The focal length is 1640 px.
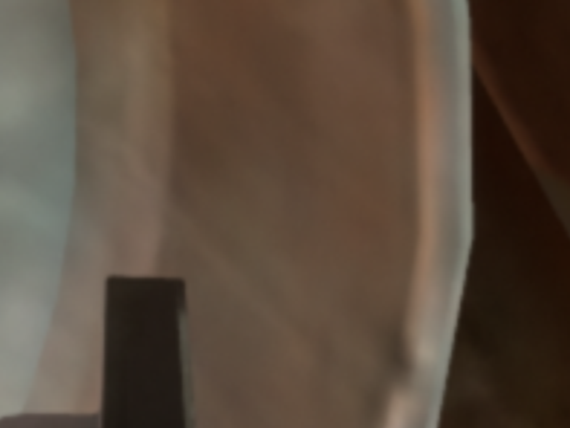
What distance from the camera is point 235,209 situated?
8.87 inches

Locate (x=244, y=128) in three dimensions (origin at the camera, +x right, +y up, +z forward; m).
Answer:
(-0.005, 0.011, 0.221)

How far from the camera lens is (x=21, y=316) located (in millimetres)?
268

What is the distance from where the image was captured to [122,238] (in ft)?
0.841

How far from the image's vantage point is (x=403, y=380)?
0.196 metres

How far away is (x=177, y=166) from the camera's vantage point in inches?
9.38

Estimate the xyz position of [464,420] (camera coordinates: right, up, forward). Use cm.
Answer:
(3.2, -3.7, 29.8)

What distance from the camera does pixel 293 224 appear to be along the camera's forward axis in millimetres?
213

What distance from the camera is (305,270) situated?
21.2 cm

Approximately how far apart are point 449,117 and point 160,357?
0.162 feet

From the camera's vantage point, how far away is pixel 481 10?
25.4 cm

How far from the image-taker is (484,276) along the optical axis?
0.288 meters

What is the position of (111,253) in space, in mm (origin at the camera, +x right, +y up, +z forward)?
(-27, -6, 260)
